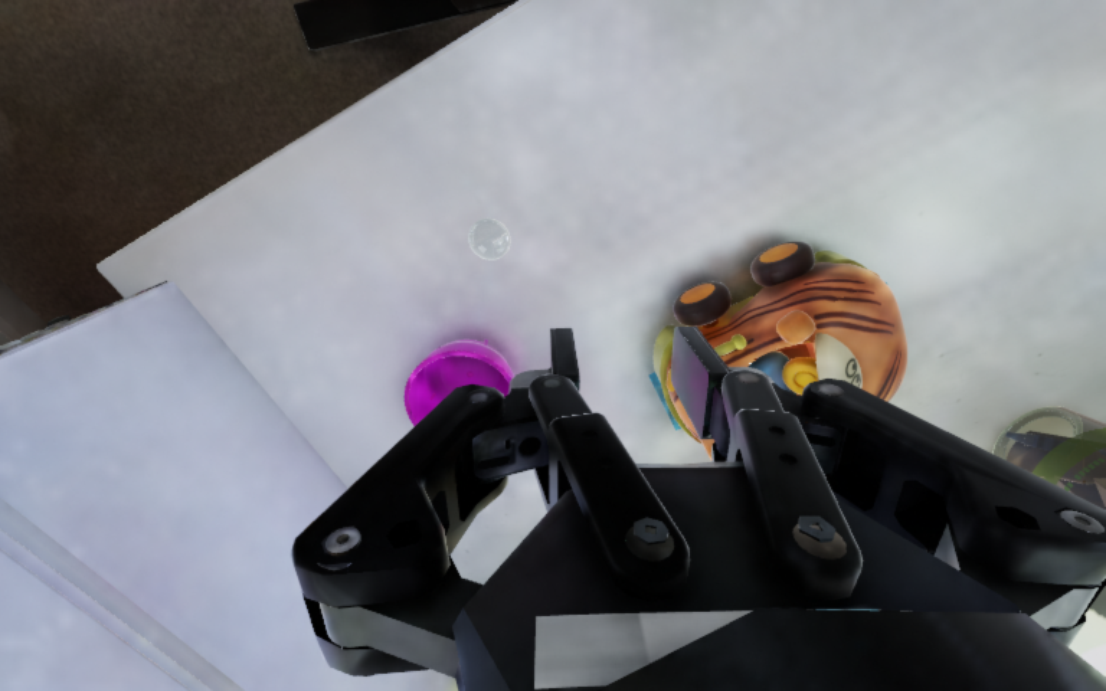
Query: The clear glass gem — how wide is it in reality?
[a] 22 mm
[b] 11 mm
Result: [a]
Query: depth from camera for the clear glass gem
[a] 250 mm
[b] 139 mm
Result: [a]
